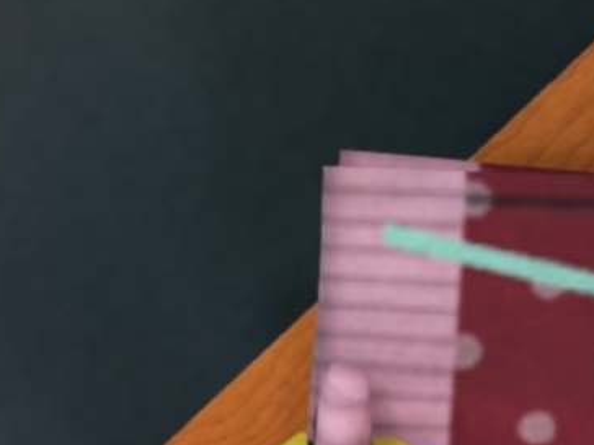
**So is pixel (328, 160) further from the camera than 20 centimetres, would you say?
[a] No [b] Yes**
[b]

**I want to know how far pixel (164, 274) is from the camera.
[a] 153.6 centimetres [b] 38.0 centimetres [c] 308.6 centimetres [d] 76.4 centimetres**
[b]

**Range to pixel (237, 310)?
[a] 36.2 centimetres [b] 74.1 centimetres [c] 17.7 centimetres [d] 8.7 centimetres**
[a]

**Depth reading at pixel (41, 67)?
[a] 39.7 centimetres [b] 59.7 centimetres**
[a]

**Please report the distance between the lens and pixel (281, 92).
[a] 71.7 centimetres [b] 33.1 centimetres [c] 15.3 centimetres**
[b]

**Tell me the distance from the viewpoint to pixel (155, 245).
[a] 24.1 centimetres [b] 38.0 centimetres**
[b]

